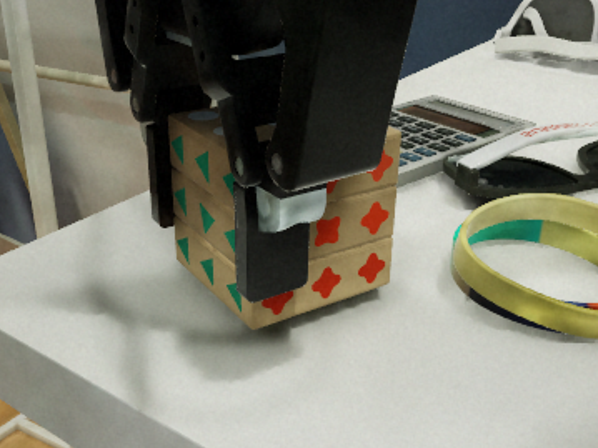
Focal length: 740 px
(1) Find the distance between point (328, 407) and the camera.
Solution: Roughly 8.1 inches.
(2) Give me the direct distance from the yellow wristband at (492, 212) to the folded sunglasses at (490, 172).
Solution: Roughly 3.4 inches.
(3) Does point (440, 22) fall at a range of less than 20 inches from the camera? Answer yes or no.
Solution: No.
